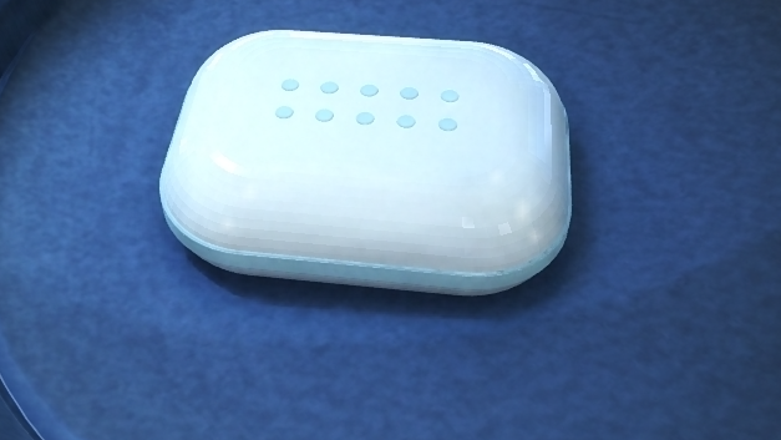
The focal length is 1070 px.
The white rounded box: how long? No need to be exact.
0.06m

